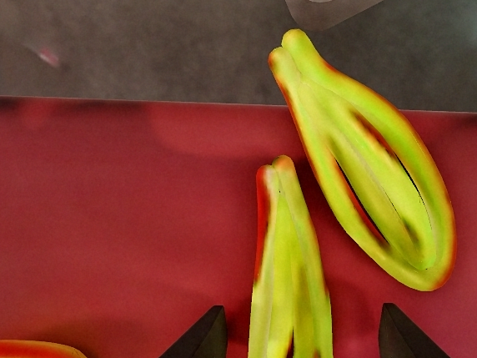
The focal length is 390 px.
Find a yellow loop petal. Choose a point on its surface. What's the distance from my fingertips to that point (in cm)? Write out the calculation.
Where the fingertips would meet: pixel (302, 320), depth ≈ 11.4 cm
Yellow loop petal: pixel (286, 302), depth ≈ 10.2 cm
Forward = object depth − fingertip depth = 10.2 − 11.4 = -1.2 cm
Right of the fingertips ≈ -0.4 cm
Down from the fingertips ≈ -0.7 cm
Distance = √(forward² + right² + down²) = √((-1.2)² + (-0.4)² + (-0.7)²) = 1.4 cm
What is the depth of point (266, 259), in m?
0.10
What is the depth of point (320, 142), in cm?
9.5
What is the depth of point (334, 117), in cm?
9.1
